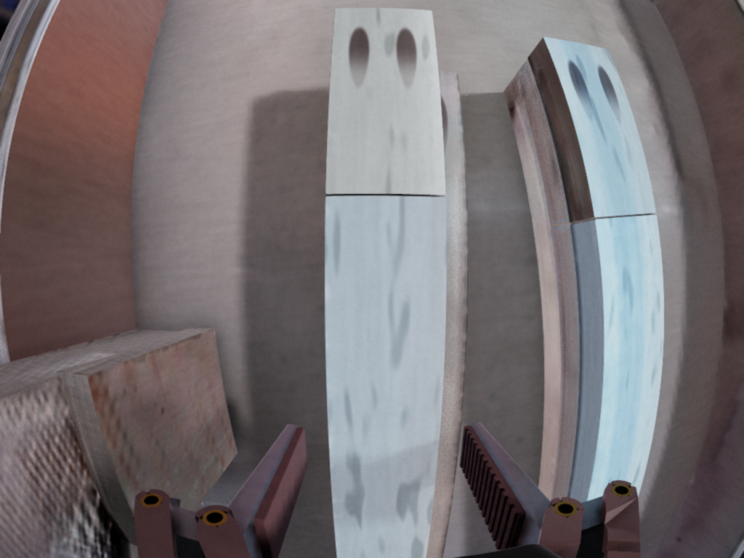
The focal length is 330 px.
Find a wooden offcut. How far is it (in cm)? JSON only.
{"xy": [531, 88], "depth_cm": 13.9}
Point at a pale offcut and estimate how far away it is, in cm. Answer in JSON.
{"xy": [398, 82], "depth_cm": 11.2}
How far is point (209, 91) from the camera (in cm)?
17.2
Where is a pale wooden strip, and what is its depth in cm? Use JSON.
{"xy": [399, 338], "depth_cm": 11.5}
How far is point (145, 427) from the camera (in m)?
0.099
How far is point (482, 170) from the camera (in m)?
0.174
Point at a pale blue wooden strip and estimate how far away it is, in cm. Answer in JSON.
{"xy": [631, 402], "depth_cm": 11.7}
